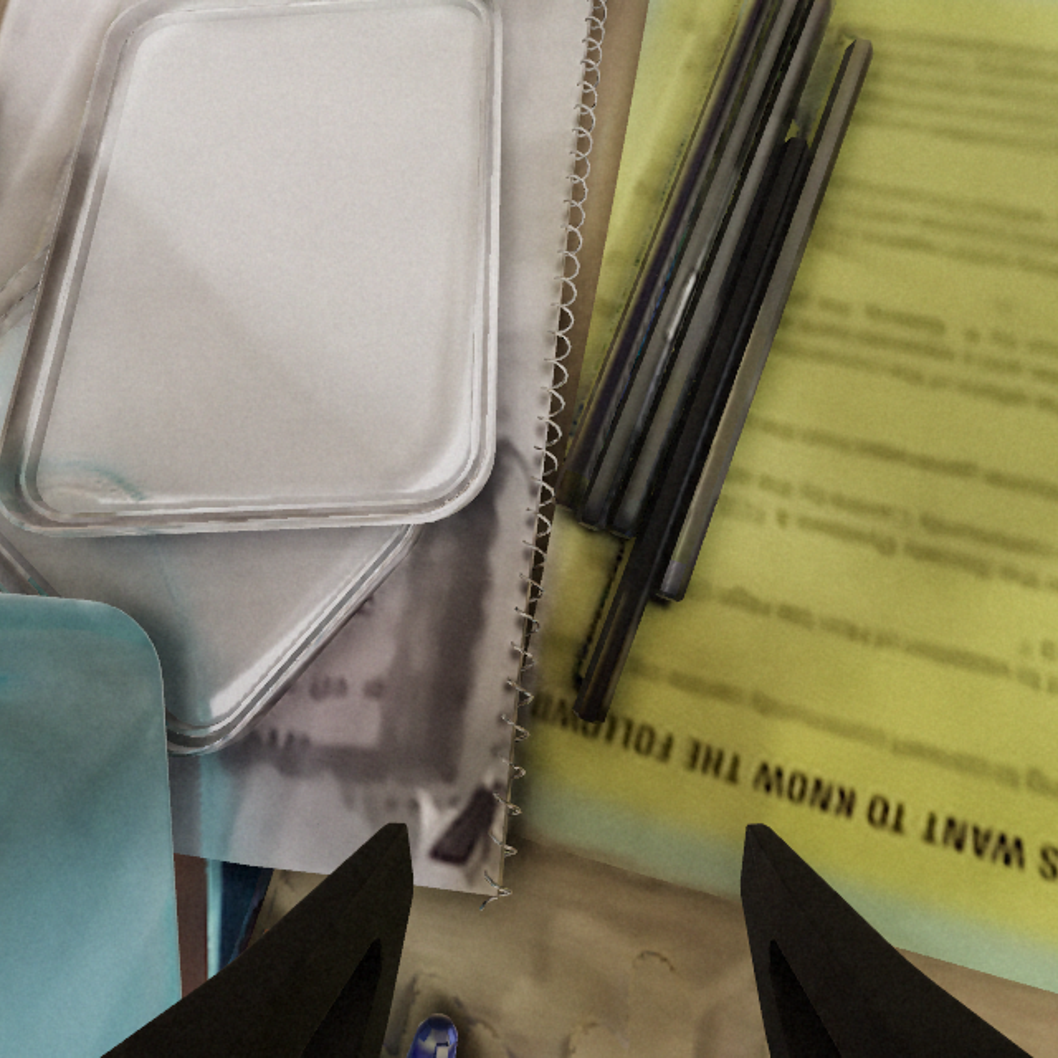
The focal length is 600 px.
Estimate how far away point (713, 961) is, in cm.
13.9
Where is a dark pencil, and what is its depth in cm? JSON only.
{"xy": [595, 708], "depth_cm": 14.3}
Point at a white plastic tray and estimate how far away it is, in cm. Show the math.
Location: (233, 331)
Edges: (44, 264), (497, 272)
Size in the image = sqrt((497 - 44)**2 + (272 - 264)**2) = 453 px
Actual size ~ 12.8 cm
Distance from the camera = focal length * actual size / size in the image = 600 * 12.8 / 453 = 17.0 cm
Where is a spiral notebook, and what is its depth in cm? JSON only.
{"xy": [346, 723], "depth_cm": 14.6}
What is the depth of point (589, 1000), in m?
0.139
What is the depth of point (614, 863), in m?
0.142
